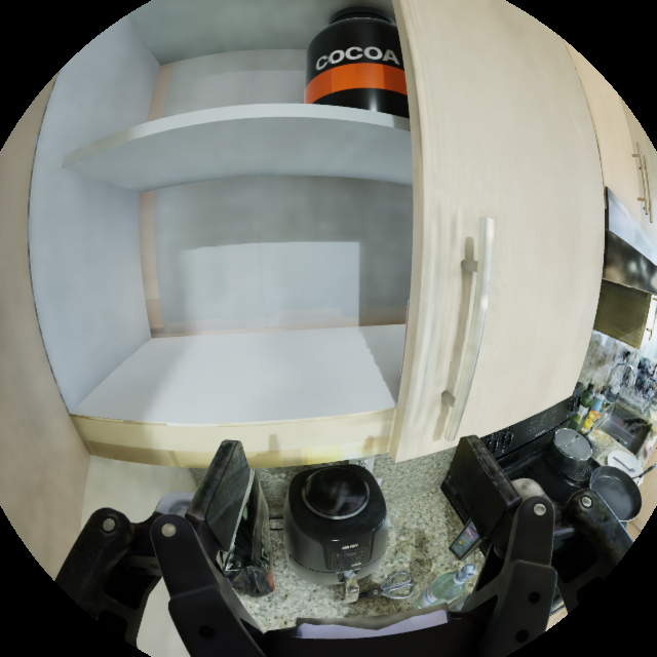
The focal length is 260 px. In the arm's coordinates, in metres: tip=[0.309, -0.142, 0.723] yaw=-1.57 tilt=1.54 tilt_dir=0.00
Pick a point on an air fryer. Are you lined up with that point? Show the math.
Air fryer: pixel (331, 540)
Going straight down, the gripper lands at: (331, 626)
Error right in the image ≈ -0.004 m
Error up in the image ≈ 0.150 m
Image right, in the arm's axes = (cos(yaw), sin(yaw)) = (cos(-1.57), sin(-1.57)) = (0.001, -1.000)
Image up, in the arm's axes = (-sin(yaw), cos(yaw)) = (1.000, 0.001)
Move = error right × image right + error up × image up = -0.004 × (0.001, -1.000) + 0.150 × (1.000, 0.001) = (0.150, 0.004) m
Target = tip + move = (0.309, -0.142) + (0.150, 0.004) = (0.459, -0.138) m
Length of the move = √(0.150² + 0.004²) = 0.150 m
Lined up (within 0.02 m)? 0.150 ≥ 0.02, so no
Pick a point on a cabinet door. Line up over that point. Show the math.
Cabinet door: pixel (496, 362)
Going straight down, the gripper lands at: (331, 626)
Error right in the image ≈ 0.176 m
Error up in the image ≈ 0.139 m
Image right, in the arm's axes = (cos(yaw), sin(yaw)) = (cos(-1.57), sin(-1.57)) = (0.001, -1.000)
Image up, in the arm's axes = (-sin(yaw), cos(yaw)) = (1.000, 0.001)
Move = error right × image right + error up × image up = 0.176 × (0.001, -1.000) + 0.139 × (1.000, 0.001) = (0.139, -0.176) m
Target = tip + move = (0.309, -0.142) + (0.139, -0.176) = (0.448, -0.318) m
Length of the move = √(0.139² + (-0.176)²) = 0.224 m
Lined up before moving (within 0.02 m)? 0.224 ≥ 0.02, so no
